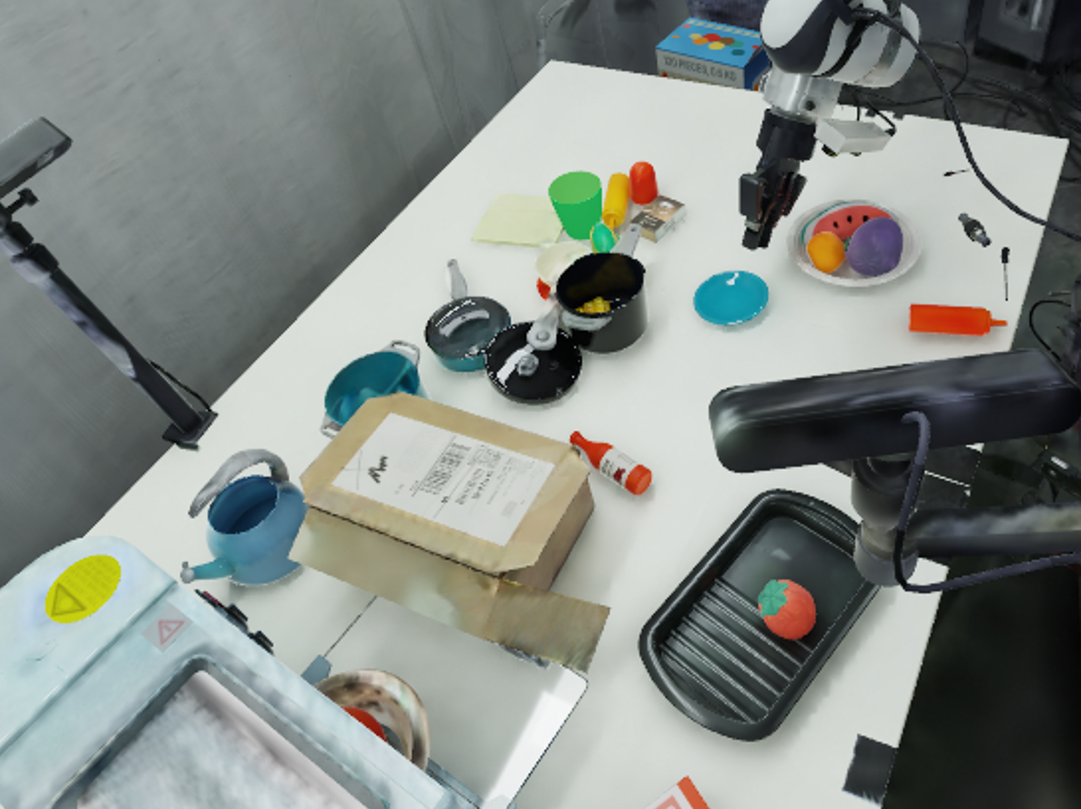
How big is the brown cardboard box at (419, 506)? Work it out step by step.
True span ≈ 28.5 cm
Edges: (305, 469), (568, 555)
Apparent span = √((568 − 305)² + (555 − 469)²) = 277 px
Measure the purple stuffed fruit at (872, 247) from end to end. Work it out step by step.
True span ≈ 7.4 cm
Edges: (843, 247), (902, 247)
Apparent span = 902 − 843 = 59 px
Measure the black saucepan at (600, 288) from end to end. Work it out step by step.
True span ≈ 13.5 cm
Edges: (597, 253), (606, 353)
Apparent span = √((606 − 597)² + (353 − 253)²) = 100 px
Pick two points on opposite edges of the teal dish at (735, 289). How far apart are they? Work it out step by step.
True span ≈ 9.9 cm
Edges: (692, 298), (767, 298)
Apparent span = 767 − 692 = 75 px
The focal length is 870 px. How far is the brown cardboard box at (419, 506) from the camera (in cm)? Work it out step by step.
Depth = focal length × true span / apparent span = 870 × 28.5 / 277 = 89.5 cm
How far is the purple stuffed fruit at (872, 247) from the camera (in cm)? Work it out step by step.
Depth = focal length × true span / apparent span = 870 × 7.4 / 59 = 109.1 cm
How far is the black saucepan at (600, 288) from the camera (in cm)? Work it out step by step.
Depth = focal length × true span / apparent span = 870 × 13.5 / 100 = 117.5 cm
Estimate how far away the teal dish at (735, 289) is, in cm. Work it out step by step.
Depth = focal length × true span / apparent span = 870 × 9.9 / 75 = 114.8 cm
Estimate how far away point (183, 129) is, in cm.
127.2
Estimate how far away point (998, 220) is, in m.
1.207
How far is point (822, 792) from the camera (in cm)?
74.8
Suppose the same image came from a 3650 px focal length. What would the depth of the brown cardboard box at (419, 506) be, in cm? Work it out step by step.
Depth = focal length × true span / apparent span = 3650 × 28.5 / 277 = 375.5 cm
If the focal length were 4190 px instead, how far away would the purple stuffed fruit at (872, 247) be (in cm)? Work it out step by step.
Depth = focal length × true span / apparent span = 4190 × 7.4 / 59 = 525.5 cm
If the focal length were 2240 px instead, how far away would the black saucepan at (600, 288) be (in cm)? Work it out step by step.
Depth = focal length × true span / apparent span = 2240 × 13.5 / 100 = 302.4 cm
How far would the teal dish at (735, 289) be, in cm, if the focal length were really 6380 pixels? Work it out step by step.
Depth = focal length × true span / apparent span = 6380 × 9.9 / 75 = 842.2 cm
